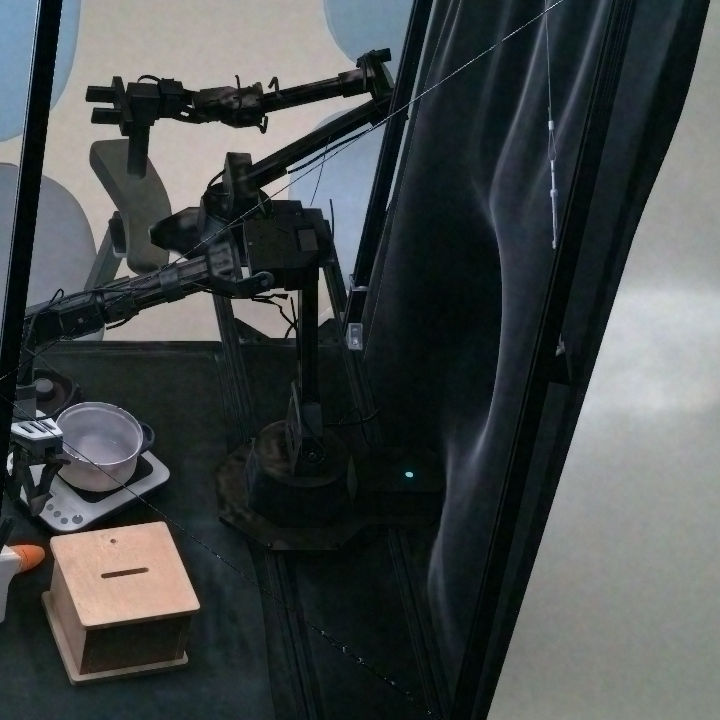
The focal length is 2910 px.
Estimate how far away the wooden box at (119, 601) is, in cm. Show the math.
Physical size ≈ 18.2 cm
Edge pixels: (108, 529), (132, 676)
Size in pixels = √((132 - 108)² + (676 - 529)²) = 149 px
Depth = focal length × physical size / size in pixels = 2910 × 18.2 / 149 = 355.4 cm
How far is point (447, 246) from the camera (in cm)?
369.7
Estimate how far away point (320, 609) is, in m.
3.675
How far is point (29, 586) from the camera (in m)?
3.627
